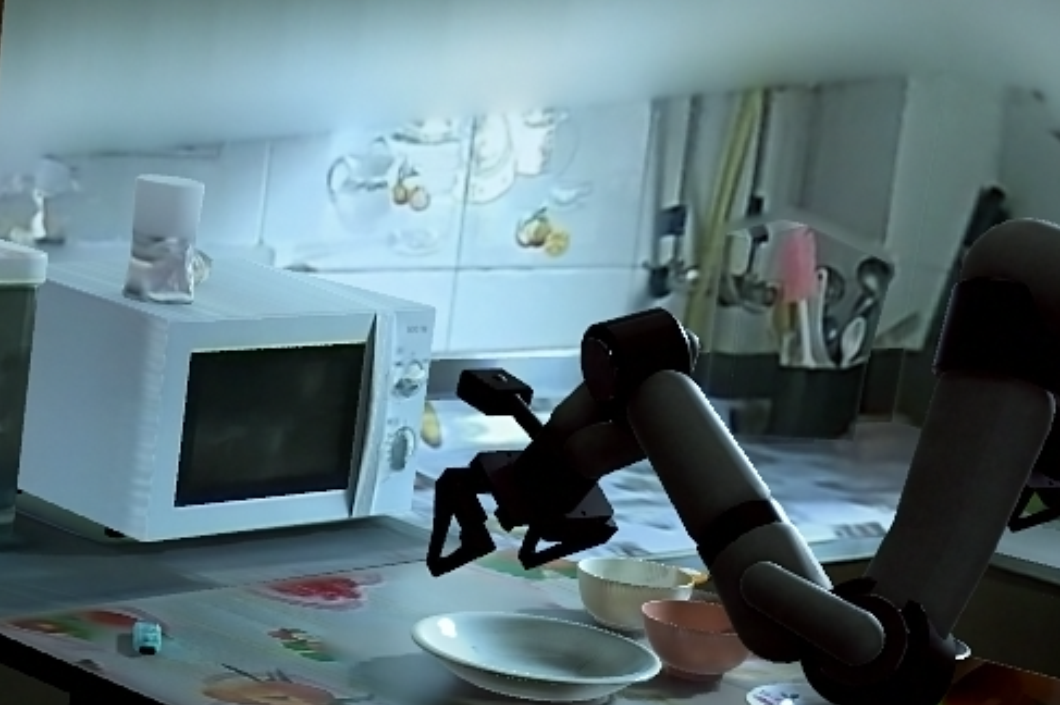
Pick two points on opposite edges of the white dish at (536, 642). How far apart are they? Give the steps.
Physical size: about 19.9 cm
Edges: (414, 640), (654, 674)
Size in pixels = sqrt((654 - 414)^2 + (674 - 640)^2) = 242 px
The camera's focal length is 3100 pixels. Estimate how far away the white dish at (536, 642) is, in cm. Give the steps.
Distance from the camera = focal length * physical size / size in pixels = 3100 * 19.9 / 242 = 254.9 cm
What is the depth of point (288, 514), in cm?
309.3
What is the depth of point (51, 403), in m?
3.062
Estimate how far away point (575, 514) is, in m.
2.268
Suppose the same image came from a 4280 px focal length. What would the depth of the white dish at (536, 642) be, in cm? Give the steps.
Distance from the camera = focal length * physical size / size in pixels = 4280 * 19.9 / 242 = 352.0 cm
